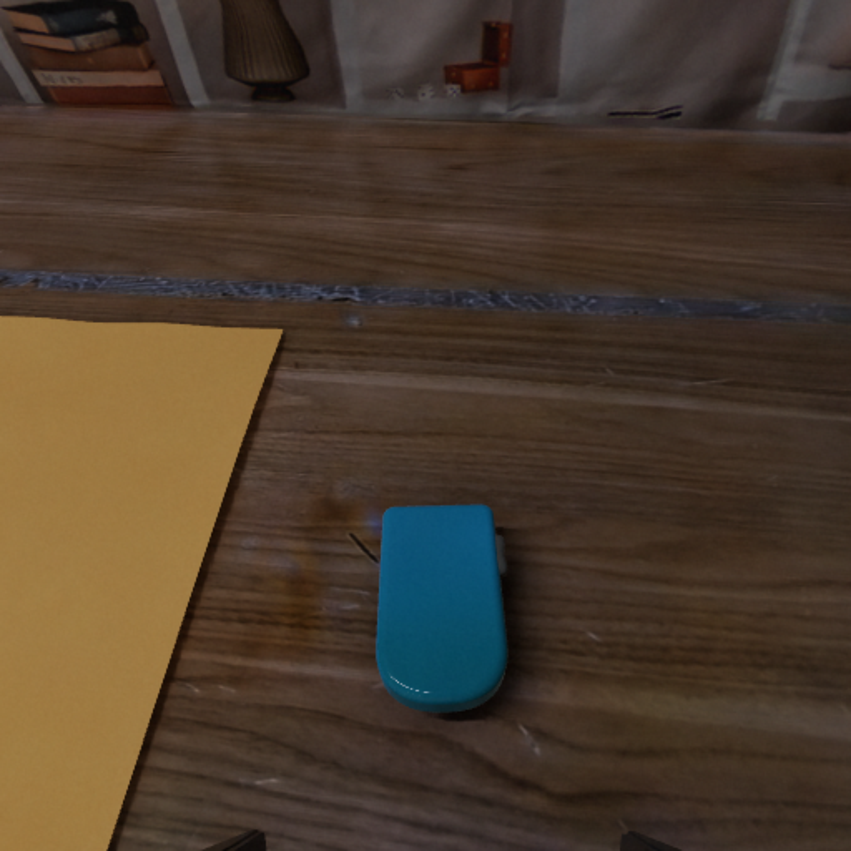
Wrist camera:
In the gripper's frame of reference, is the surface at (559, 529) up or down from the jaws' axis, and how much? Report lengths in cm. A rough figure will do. It's 3 centimetres down in the gripper's frame.
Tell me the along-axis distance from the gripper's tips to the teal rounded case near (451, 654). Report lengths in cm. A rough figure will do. About 12 centimetres along the axis.
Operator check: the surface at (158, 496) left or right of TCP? Left, as far as I can tell.
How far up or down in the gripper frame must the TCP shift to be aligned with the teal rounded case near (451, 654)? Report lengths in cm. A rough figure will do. Shift 4 centimetres down.
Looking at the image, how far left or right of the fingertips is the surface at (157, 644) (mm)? Close to 125 millimetres to the left.
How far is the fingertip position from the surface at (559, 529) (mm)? 207 millimetres away.
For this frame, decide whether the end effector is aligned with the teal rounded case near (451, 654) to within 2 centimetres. no
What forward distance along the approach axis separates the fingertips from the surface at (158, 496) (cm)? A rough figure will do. Estimated 21 centimetres.
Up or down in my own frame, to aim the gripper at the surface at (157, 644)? The gripper should go down.
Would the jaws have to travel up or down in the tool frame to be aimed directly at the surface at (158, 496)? Move the gripper down.
